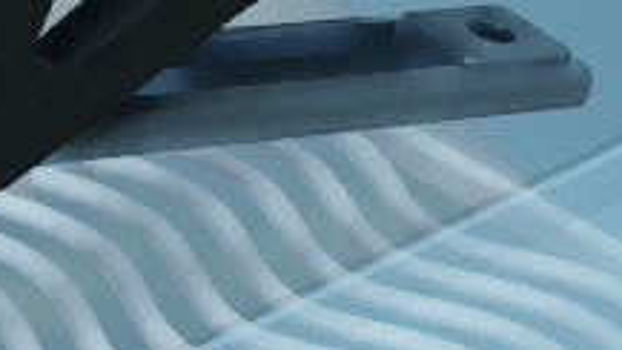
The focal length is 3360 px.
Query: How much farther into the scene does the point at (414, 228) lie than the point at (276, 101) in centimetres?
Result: roughly 7.3 centimetres
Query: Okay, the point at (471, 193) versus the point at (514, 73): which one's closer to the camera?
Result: the point at (514, 73)
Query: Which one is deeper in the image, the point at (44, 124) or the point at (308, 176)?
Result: the point at (308, 176)
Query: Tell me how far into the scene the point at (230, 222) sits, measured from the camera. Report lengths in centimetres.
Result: roughly 42.9 centimetres
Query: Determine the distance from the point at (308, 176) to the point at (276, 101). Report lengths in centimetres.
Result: roughly 8.1 centimetres
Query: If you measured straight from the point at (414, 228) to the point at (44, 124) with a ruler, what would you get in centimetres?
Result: roughly 11.0 centimetres
